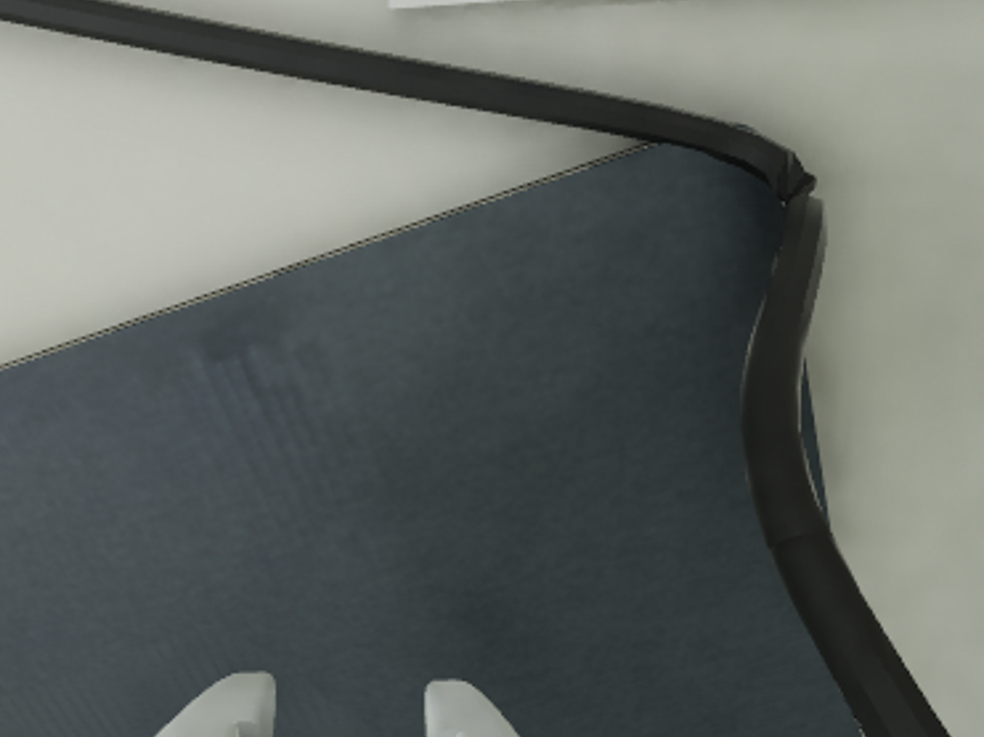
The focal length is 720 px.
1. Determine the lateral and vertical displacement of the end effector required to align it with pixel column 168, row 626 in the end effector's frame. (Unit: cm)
left by 2.3 cm; down by 2.0 cm
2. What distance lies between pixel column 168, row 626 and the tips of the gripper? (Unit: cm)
4.3 cm
